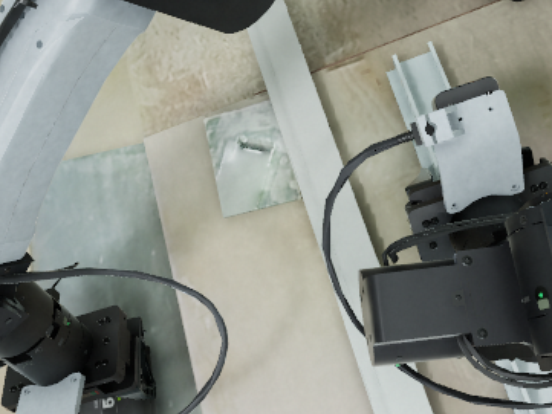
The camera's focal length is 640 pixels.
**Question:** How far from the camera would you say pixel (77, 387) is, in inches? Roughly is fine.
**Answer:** 19in

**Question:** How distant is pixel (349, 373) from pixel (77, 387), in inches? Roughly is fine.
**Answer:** 8in

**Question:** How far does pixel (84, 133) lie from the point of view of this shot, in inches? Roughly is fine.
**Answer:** 28in

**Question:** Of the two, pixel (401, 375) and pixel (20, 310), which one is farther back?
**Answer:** pixel (401, 375)

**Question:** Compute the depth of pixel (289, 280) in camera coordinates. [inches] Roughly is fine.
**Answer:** 22in

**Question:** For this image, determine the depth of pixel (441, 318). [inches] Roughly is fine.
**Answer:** 13in

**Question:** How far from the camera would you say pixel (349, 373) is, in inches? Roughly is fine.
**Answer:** 21in

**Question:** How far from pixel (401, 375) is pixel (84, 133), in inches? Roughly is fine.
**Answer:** 17in

